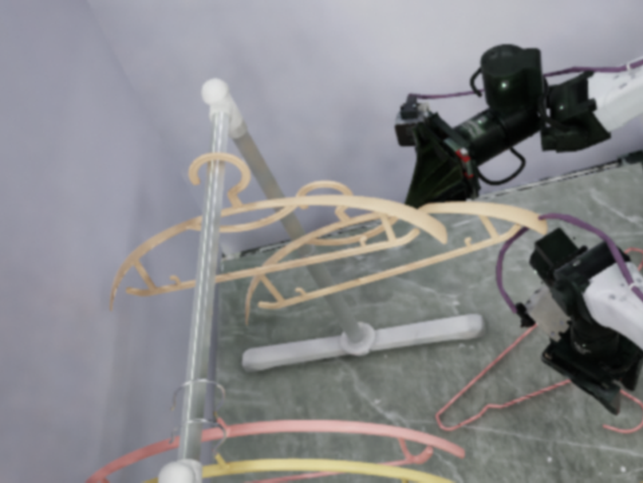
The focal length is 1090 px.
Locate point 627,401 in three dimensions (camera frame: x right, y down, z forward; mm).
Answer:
(408, 213, 1442)

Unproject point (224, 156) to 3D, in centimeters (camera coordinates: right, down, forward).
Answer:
(-10.2, -9.0, 115.2)

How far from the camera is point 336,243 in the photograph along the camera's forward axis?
1.346 metres

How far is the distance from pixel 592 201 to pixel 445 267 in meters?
0.250

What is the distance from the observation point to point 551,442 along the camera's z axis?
1.440 metres

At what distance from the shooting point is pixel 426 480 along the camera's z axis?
1.019 meters

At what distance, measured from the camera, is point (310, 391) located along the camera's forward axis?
161.9 cm

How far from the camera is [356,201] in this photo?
3.962ft

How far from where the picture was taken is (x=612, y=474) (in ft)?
4.538

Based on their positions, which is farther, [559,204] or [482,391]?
[559,204]

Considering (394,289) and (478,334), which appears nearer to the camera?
(478,334)

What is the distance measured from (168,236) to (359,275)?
1.788 ft

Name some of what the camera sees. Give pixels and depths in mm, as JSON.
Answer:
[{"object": "tan hanger", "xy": [498, 211], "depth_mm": 1283}, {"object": "pink hanger", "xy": [343, 425], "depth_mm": 1029}, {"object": "yellow hanger", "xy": [227, 470], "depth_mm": 1008}, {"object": "clothes rack", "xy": [366, 341], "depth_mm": 1610}]

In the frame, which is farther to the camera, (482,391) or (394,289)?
(394,289)

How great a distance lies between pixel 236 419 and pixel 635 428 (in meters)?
0.580

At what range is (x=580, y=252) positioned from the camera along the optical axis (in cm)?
126.1

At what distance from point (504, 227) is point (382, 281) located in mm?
209

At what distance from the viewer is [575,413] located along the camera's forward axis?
1.455 metres
